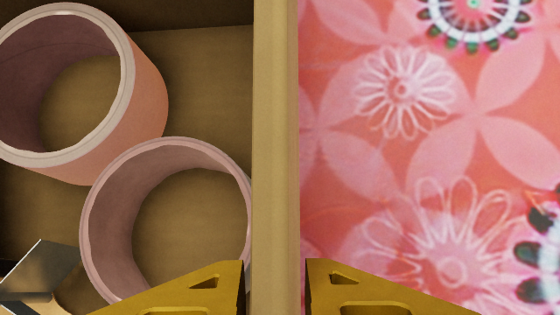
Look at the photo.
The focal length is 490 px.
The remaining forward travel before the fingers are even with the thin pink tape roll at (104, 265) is 10.0 centimetres.
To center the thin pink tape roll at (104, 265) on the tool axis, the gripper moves 8.1 centimetres to the left and 9.4 centimetres down.
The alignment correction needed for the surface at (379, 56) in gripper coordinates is 6.2 centimetres to the right and 2.8 centimetres down.
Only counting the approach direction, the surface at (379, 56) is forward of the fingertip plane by 20.2 centimetres.
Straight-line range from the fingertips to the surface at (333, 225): 17.3 centimetres.
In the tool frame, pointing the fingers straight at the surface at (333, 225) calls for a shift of 3.3 centimetres to the right and 10.1 centimetres down.
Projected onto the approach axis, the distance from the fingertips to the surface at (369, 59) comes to 20.2 centimetres.
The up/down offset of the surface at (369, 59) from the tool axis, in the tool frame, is 3.0 centimetres down.
